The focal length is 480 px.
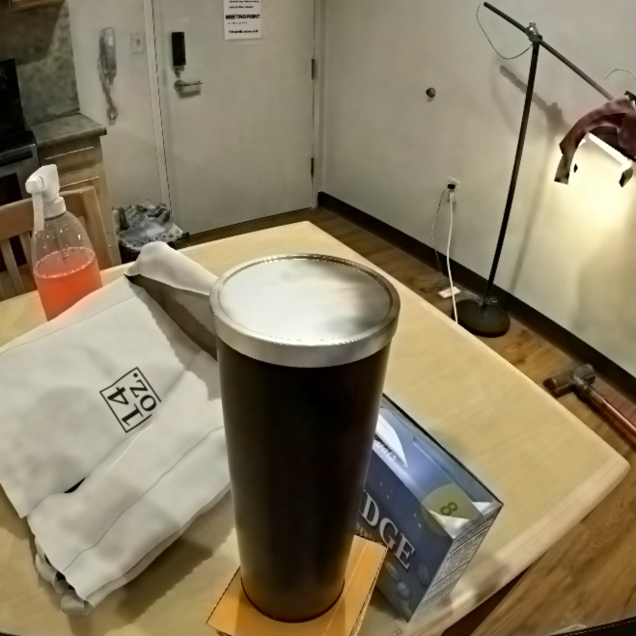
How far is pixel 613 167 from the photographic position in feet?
4.96

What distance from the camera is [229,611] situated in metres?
0.21

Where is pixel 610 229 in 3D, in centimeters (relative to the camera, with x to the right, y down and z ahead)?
(111.3, -36.1, 160.2)

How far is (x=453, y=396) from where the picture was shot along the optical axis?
55.6 cm

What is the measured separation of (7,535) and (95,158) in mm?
1659

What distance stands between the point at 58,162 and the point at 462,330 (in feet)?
5.32

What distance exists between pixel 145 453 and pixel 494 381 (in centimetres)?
42.3

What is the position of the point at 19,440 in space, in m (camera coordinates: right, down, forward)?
(-0.285, 0.112, 0.390)

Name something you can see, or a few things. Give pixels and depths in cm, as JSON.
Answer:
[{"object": "white bag", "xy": [96, 489], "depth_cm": 36.4}, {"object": "dark brown tumbler", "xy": [326, 428], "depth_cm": 13.6}]

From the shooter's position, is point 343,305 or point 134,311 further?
point 134,311

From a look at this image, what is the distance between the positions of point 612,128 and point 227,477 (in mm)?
1452

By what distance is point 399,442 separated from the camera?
1.041 feet

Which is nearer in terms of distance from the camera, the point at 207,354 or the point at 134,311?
the point at 207,354

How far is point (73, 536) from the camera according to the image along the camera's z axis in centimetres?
32.7

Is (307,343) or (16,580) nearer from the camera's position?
(307,343)

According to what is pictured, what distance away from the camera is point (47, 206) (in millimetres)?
491

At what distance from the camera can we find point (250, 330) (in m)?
0.12

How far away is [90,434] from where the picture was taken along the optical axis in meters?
0.42
